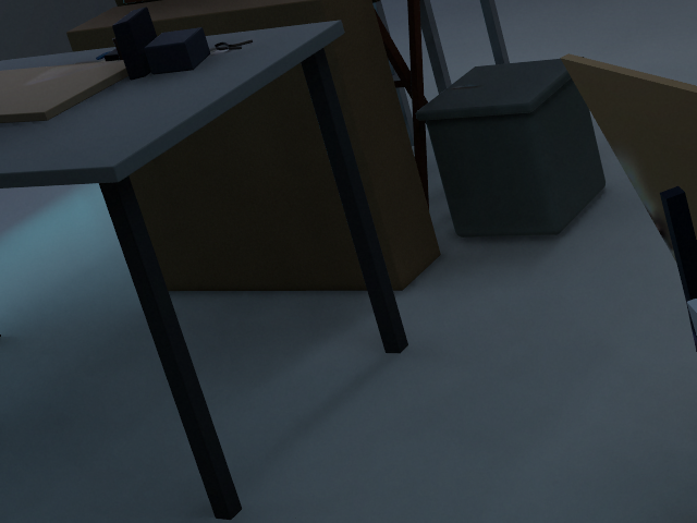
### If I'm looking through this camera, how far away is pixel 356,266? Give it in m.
3.90

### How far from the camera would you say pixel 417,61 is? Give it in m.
4.02

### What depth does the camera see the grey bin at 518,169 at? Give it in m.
3.87

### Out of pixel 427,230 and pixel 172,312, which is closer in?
pixel 172,312

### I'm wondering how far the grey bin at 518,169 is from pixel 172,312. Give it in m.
1.23

